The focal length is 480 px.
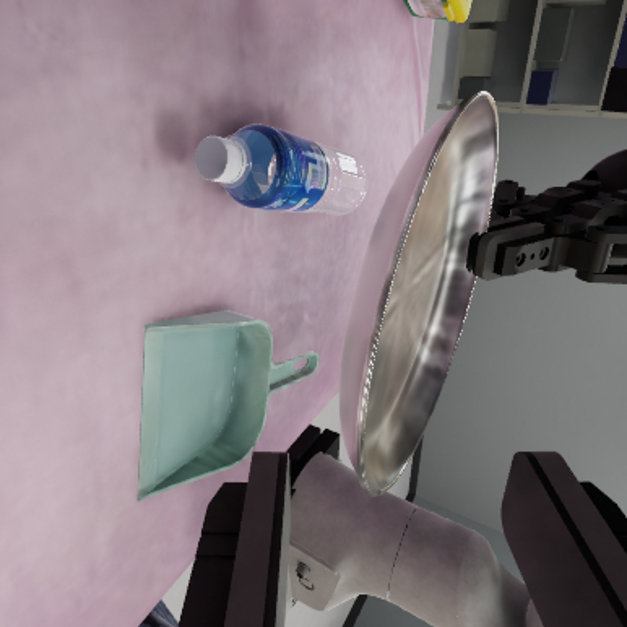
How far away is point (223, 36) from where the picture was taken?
0.337 metres

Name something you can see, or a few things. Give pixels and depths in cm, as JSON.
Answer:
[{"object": "clear plastic bottle", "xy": [288, 182], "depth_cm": 34.6}, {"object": "metal plate", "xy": [405, 343], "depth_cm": 20.0}, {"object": "green dustpan", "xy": [203, 389], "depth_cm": 42.0}]

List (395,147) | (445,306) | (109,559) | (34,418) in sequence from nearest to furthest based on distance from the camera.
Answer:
(445,306) < (34,418) < (109,559) < (395,147)

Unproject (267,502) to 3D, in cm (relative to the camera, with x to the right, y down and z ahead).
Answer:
(-0.8, 3.1, 8.1)

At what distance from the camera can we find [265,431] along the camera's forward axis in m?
0.544

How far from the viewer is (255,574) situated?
70 mm

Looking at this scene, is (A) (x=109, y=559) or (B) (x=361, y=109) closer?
(A) (x=109, y=559)

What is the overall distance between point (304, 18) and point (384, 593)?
606 mm

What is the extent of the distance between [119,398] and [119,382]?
13mm

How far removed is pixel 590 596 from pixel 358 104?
1.813 feet

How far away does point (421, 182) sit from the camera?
110mm

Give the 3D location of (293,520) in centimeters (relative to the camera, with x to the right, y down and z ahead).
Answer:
(-2.5, 24.8, 59.3)

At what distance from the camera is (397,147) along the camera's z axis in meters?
0.684

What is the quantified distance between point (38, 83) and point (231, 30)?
0.161 m

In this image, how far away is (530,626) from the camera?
51.7cm

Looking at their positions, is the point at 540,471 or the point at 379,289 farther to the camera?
the point at 379,289

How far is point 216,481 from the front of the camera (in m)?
0.480

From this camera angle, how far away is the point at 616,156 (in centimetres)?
27.6
